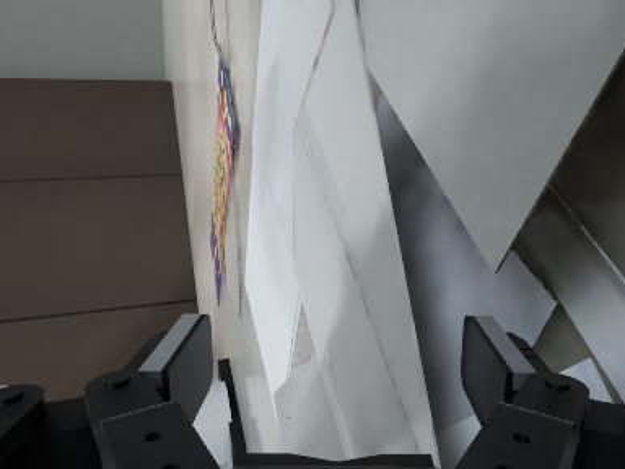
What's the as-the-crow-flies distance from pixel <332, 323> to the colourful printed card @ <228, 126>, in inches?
approx 17.1in
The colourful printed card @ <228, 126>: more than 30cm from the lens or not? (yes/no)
Yes.
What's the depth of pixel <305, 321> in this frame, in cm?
38.7cm, roughly.
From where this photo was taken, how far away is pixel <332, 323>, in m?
0.253m from the camera.
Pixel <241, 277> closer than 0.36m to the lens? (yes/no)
No.
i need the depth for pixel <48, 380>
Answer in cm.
Roughly 140.5cm from the viewpoint.
